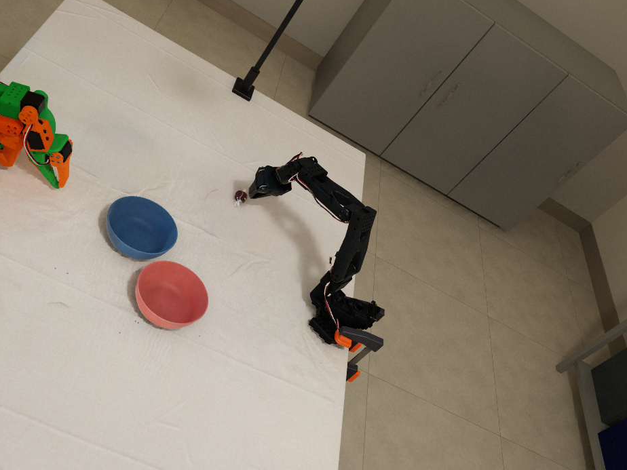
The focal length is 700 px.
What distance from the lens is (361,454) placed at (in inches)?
86.72

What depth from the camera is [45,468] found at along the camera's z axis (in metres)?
0.920

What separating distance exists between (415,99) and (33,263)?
7.448ft

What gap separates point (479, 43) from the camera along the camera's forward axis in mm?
2885

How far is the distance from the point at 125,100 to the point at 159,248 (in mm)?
392

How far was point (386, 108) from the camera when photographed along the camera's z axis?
3.133m

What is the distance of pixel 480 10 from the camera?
9.227 feet

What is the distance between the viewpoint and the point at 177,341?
1158mm

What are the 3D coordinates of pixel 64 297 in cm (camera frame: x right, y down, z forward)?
(-39.1, 9.8, 109.5)

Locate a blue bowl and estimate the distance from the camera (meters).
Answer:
[129,215], 1.259 meters

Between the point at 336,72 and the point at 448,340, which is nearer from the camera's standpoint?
the point at 448,340

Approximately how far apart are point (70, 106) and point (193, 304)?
1.591ft

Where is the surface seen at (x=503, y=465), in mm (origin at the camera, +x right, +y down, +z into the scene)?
(687, 835, 2520)

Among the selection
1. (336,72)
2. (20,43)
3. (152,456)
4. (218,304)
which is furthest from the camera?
(336,72)

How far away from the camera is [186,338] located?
117.2 centimetres

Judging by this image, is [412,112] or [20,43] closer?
[20,43]

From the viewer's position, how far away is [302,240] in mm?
1493

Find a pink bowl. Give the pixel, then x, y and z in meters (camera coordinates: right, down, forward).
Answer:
[175, 297], at (-0.239, 0.108, 1.209)

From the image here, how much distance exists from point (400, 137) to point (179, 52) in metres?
1.710
